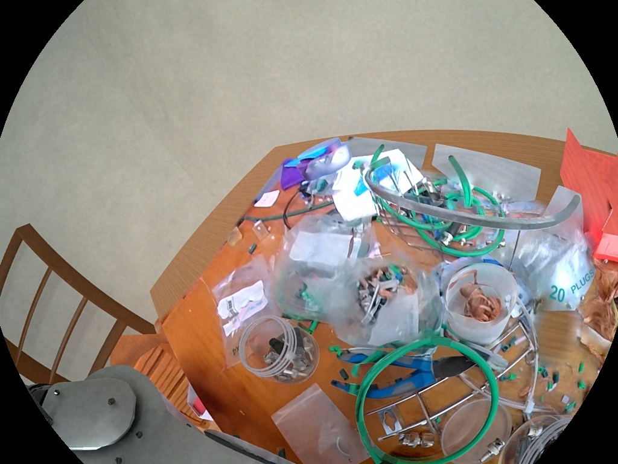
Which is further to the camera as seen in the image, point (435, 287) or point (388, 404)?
point (435, 287)

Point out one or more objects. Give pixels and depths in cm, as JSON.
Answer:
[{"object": "label bag", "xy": [229, 309], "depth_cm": 32.1}, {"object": "blue handled pliers", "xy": [447, 368], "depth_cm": 13.6}]

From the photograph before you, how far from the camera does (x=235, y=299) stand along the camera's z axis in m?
0.32

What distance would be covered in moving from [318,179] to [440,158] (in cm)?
22.5

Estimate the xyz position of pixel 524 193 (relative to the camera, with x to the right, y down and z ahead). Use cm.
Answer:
(29.9, -5.4, 20.2)

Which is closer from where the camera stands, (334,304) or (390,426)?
(390,426)

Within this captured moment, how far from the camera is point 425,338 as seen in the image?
0.15m

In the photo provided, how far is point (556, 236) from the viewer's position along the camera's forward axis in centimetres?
13.8

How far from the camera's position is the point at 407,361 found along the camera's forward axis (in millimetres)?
160

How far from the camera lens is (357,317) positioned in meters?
0.22

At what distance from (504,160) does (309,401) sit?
0.42 metres

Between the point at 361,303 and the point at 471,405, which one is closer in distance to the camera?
the point at 471,405

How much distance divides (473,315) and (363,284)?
0.13m

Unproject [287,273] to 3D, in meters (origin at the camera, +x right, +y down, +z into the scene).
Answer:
(-0.030, 0.059, 0.308)

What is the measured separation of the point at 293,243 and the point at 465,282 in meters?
0.24

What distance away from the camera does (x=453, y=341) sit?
13.6cm

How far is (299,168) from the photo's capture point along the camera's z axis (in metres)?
0.43

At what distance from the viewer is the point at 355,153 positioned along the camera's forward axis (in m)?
0.44
